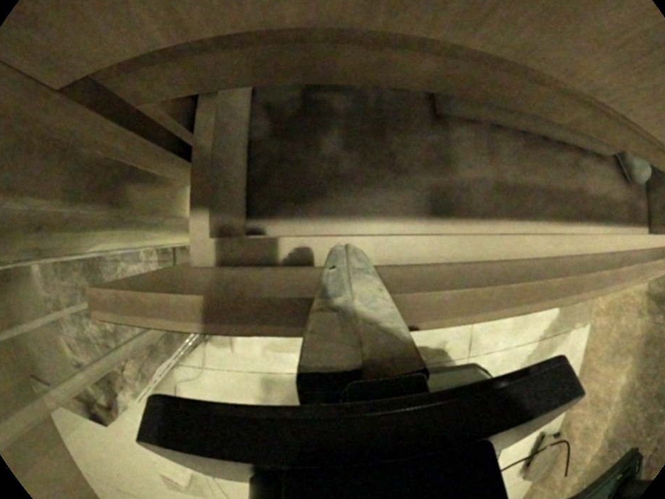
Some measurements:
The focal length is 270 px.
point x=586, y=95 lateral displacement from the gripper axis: right 6 inches
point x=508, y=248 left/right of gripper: right
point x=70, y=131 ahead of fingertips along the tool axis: 2 inches
